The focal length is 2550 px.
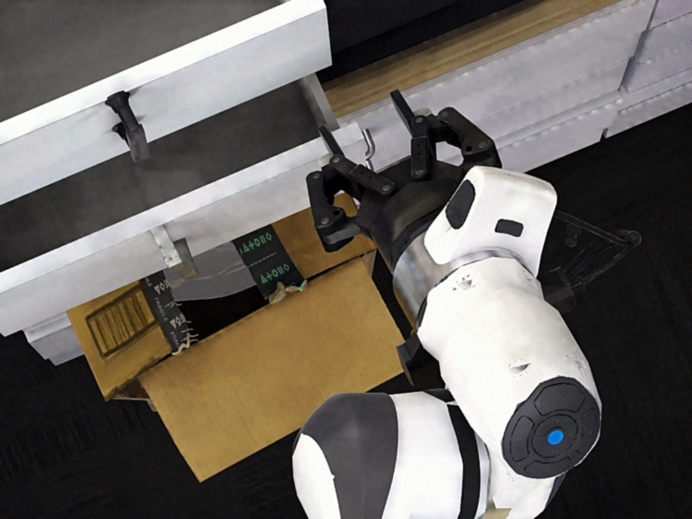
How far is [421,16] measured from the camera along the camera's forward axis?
251.7cm

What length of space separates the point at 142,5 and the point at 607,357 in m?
1.50

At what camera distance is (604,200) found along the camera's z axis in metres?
3.39

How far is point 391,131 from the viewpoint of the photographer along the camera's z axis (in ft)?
8.90

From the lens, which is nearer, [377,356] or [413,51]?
[377,356]

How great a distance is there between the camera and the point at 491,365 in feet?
5.32

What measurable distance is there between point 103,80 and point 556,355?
408 mm

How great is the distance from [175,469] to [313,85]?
140.0 cm

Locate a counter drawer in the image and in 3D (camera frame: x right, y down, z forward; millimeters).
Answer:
(495, 126), at (173, -154, 2942)

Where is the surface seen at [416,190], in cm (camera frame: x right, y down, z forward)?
(4.8, -4.7, 175.0)

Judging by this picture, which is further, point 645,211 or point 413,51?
point 645,211

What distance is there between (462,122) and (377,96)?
2.456 feet

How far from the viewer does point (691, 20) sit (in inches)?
109.72

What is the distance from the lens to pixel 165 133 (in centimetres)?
196.6

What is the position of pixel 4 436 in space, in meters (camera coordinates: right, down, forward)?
(-0.449, 0.233, 3.351)

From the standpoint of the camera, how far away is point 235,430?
7.380 ft

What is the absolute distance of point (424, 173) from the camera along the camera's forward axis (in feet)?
5.87

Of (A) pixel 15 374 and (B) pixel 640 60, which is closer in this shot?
(B) pixel 640 60
